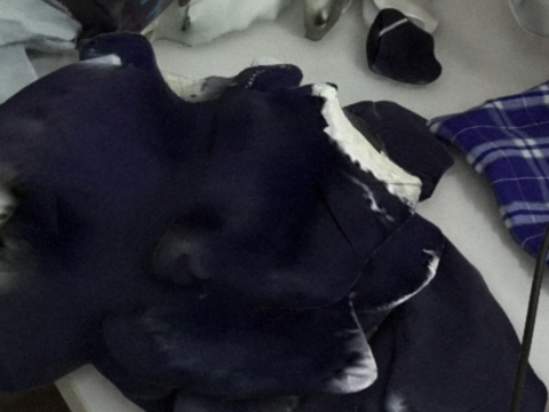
Looking at the picture, what's the actual width of the black sock near <412, 60>?
=> 0.07 metres
What distance separates the navy garment near <137, 177> from the black sock near <412, 60>?
=> 0.41 metres
How far away does the black sock near <412, 60> sit from the point where this was shot?
=> 1.35 metres
